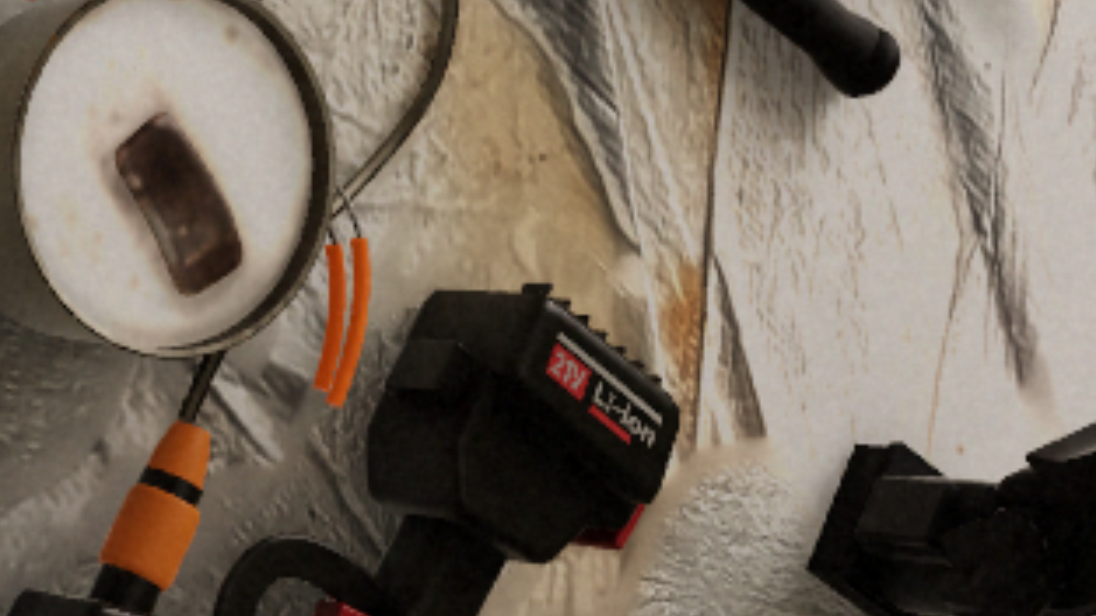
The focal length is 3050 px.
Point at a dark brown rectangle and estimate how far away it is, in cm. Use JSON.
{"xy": [155, 155], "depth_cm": 99.9}
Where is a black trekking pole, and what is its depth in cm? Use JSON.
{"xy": [796, 12], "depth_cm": 123.2}
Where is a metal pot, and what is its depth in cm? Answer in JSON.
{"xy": [155, 50], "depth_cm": 100.5}
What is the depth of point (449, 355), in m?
1.086
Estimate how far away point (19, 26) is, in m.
1.014
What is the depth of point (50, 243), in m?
0.977
